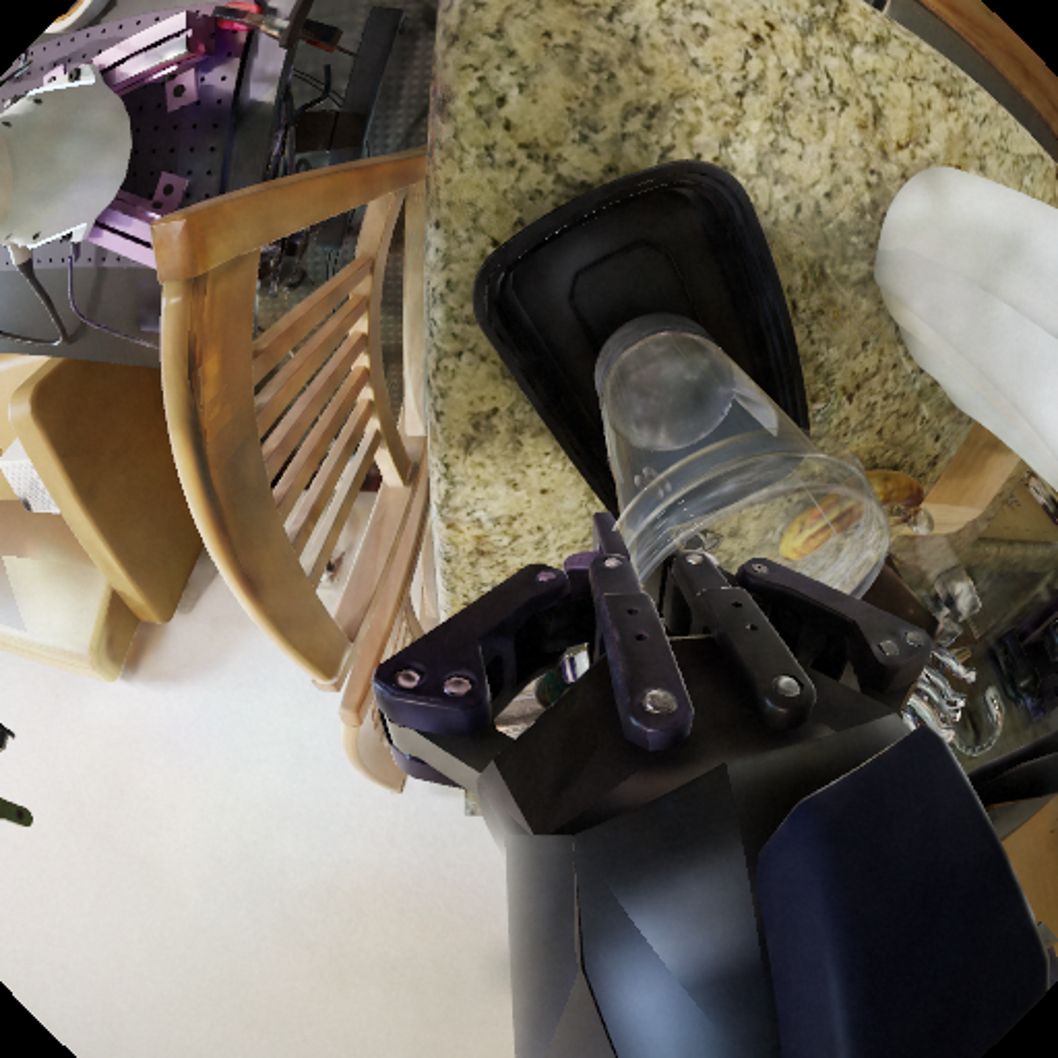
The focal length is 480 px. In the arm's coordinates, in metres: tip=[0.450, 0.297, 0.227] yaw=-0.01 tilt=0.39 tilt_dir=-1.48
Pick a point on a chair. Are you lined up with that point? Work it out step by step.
Chair: pixel (197, 313)
Spot straight below the gripper: (573, 351)
Error right in the image ≈ -0.188 m
Error up in the image ≈ 0.075 m
Image right, in the arm's axes = (cos(yaw), sin(yaw)) = (cos(-0.01), sin(-0.01)) = (1.000, -0.010)
Image up, in the arm's axes = (-sin(yaw), cos(yaw)) = (0.010, 1.000)
Move = error right × image right + error up × image up = -0.188 × (1.000, -0.010) + 0.075 × (0.010, 1.000) = (-0.187, 0.077) m
Goal = tip + move = (0.450, 0.297) + (-0.187, 0.077) = (0.263, 0.374) m
Length of the move = √((-0.187)² + 0.077²) = 0.202 m
Lined up (within 0.02 m)? 0.202 ≥ 0.02, so no
